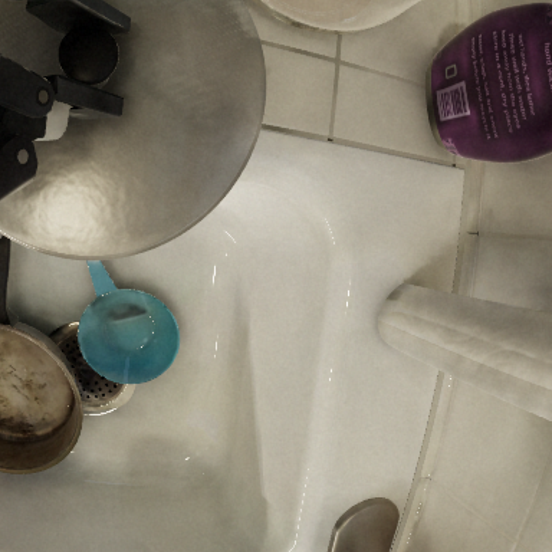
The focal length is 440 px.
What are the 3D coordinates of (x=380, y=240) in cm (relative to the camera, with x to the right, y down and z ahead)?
(7.4, -2.4, 30.8)

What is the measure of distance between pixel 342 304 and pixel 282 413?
12.1 cm

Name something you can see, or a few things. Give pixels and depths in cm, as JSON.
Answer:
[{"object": "small blue measuring cup", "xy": [112, 319], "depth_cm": 43.5}, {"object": "purple soap bottle", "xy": [499, 102], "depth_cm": 23.3}]

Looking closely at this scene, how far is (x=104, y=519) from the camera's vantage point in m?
0.388

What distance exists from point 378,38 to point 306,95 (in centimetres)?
7.8

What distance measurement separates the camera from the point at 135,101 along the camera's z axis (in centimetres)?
16.3

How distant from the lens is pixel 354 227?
30.0 cm

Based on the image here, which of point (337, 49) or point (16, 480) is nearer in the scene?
point (337, 49)

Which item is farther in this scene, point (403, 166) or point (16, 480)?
point (16, 480)

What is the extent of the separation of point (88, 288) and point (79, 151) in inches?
11.52

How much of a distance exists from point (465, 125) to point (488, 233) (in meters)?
0.094

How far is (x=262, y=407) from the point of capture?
1.326 feet

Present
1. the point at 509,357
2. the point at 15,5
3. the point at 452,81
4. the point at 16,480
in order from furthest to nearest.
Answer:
1. the point at 16,480
2. the point at 452,81
3. the point at 509,357
4. the point at 15,5

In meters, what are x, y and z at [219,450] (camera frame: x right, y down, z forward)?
(-0.063, 0.203, 0.481)

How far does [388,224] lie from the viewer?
30.9 cm

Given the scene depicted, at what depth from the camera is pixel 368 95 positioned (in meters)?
0.287

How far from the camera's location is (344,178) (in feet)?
0.956

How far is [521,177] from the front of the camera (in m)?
0.284
